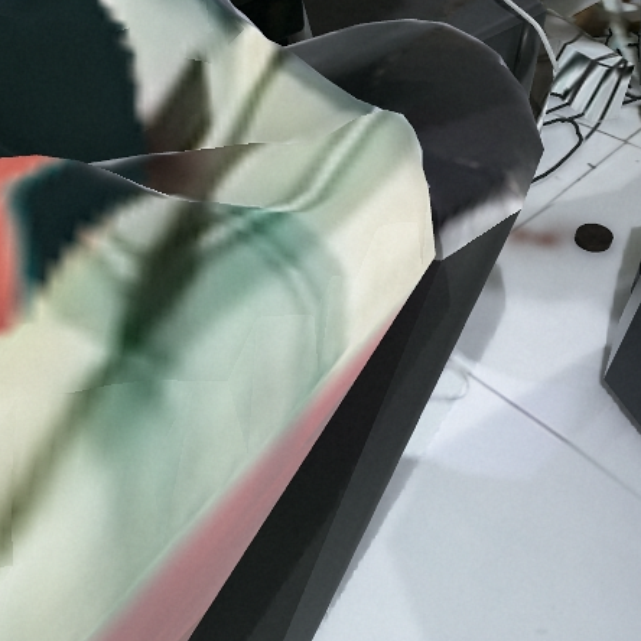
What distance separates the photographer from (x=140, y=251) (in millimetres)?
107

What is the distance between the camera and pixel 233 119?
0.511 ft

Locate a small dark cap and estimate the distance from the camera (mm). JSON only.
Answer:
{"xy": [595, 241], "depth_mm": 753}

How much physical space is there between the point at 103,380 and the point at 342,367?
64mm

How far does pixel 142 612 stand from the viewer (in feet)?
0.404

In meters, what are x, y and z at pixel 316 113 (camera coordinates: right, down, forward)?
(-0.001, -0.054, 0.160)

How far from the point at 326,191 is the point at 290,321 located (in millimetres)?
40

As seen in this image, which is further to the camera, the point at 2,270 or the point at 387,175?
the point at 387,175

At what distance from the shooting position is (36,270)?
9.7cm

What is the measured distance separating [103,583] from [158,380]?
32 millimetres

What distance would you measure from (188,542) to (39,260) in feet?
0.197

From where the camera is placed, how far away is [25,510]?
83 mm

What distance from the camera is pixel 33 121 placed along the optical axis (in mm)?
139

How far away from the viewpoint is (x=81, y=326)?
96mm

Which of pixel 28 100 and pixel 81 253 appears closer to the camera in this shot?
pixel 81 253

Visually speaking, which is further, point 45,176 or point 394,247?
point 394,247

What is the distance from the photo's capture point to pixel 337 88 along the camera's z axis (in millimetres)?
165

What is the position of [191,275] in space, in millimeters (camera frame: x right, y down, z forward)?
(-23, -8, 109)
